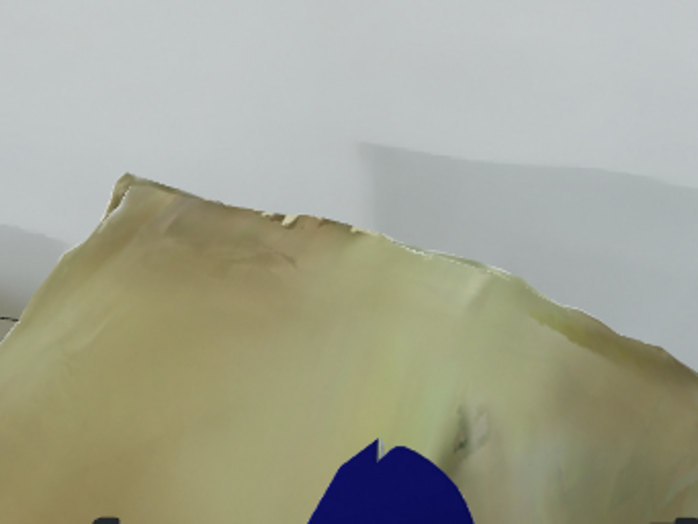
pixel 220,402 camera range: 20.9 cm.
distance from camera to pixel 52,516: 20.1 cm.
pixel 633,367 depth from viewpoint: 21.4 cm.
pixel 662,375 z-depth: 21.4 cm.
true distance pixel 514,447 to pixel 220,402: 6.4 cm.
